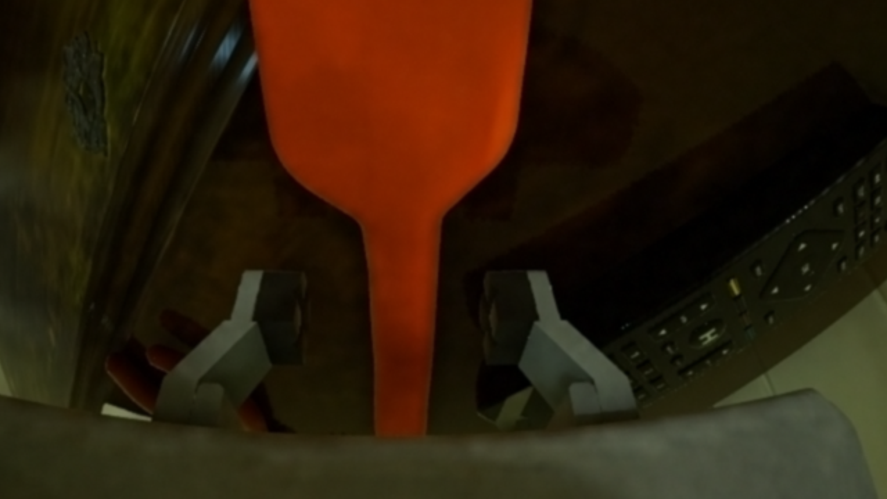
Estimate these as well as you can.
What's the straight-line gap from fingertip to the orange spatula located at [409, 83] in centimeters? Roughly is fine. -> About 5cm
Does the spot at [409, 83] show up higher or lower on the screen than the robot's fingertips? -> Higher
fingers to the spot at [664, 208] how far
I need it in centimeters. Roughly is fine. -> About 8cm
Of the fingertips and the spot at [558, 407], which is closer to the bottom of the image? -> The spot at [558, 407]
